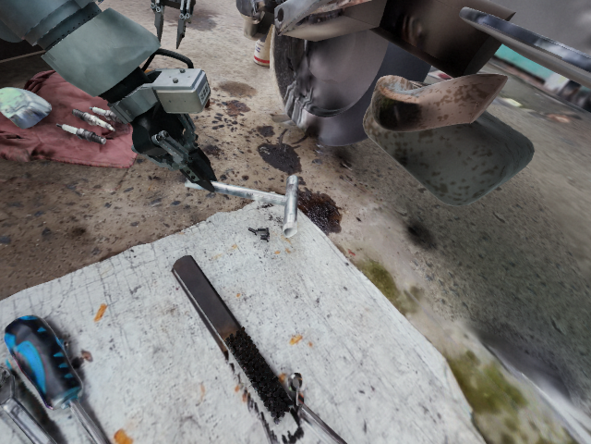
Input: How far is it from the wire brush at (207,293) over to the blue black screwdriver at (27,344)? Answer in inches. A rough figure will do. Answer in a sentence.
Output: In the real scene, the wire brush at (207,293) and the blue black screwdriver at (27,344) are separated by 7 inches, point to point.
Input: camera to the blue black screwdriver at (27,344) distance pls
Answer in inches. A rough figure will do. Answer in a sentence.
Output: Seen from the camera, the blue black screwdriver at (27,344) lies at a depth of 9 inches.
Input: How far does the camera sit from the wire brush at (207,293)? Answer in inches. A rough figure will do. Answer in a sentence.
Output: The distance from the camera to the wire brush at (207,293) is 13 inches.
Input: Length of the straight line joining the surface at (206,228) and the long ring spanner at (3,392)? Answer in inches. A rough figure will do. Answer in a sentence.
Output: Between the surface at (206,228) and the long ring spanner at (3,392), the distance is 11 inches.
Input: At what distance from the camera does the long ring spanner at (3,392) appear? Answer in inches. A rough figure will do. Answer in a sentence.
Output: The photo places the long ring spanner at (3,392) at a depth of 9 inches.
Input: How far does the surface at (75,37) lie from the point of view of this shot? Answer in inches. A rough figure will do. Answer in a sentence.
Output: The camera sees the surface at (75,37) at a depth of 7 inches.
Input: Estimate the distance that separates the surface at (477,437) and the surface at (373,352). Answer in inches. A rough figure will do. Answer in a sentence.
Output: The surface at (373,352) lies at a distance from the surface at (477,437) of about 6 inches.
